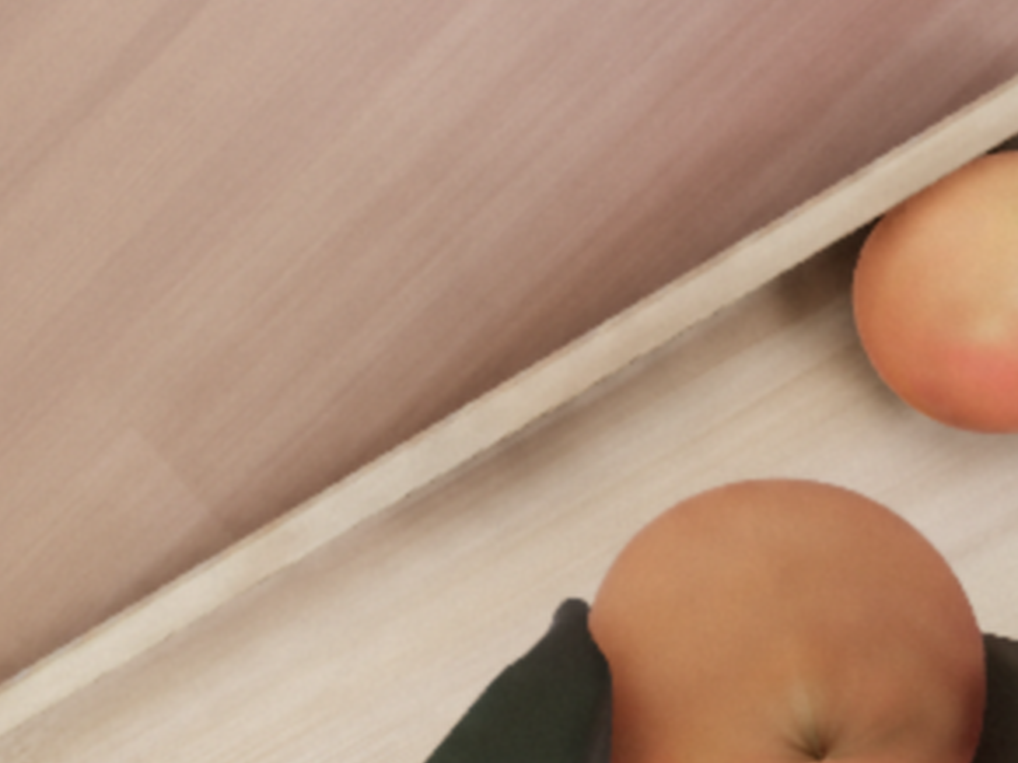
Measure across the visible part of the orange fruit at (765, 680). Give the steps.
Actual span ≈ 4.6 cm
Edges: (612, 703), (982, 649)
Apparent span = √((982 - 612)² + (703 - 649)²) = 374 px
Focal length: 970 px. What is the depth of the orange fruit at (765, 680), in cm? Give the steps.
Distance from the camera = focal length × actual span / apparent span = 970 × 4.6 / 374 = 11.9 cm
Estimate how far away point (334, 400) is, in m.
0.229
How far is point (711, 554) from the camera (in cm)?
12.0
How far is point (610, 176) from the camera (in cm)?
22.2
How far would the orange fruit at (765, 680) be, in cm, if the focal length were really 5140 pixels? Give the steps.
Distance from the camera = focal length × actual span / apparent span = 5140 × 4.6 / 374 = 63.2 cm
